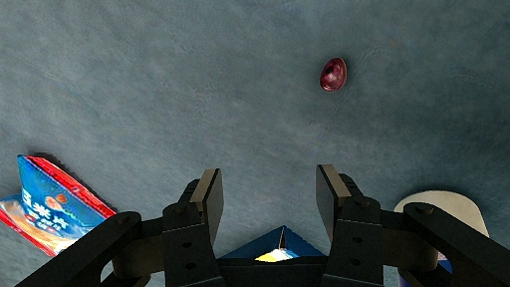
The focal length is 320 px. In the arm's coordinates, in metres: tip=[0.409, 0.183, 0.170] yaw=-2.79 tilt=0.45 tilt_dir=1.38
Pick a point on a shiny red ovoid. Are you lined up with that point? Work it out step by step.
Shiny red ovoid: pixel (330, 74)
Going straight down, the gripper lands at: (299, 84)
Gap right in the picture ~ 0.021 m
Gap up in the picture ~ 0.018 m
Picture right, in the arm's axes = (cos(yaw), sin(yaw)) = (cos(-2.79), sin(-2.79)) = (-0.939, -0.344)
Picture up, in the arm's axes = (-sin(yaw), cos(yaw)) = (0.344, -0.939)
Move = gap right * picture right + gap up * picture up = 0.021 * (-0.939, -0.344) + 0.018 * (0.344, -0.939) = (-0.014, -0.024) m
Goal = tip + move = (0.409, 0.183) + (-0.014, -0.024) = (0.395, 0.159) m
Length of the move = sqrt((-0.014)**2 + (-0.024)**2) = 0.028 m
Lined up (within 0.02 m)? 0.028 >= 0.02, so no
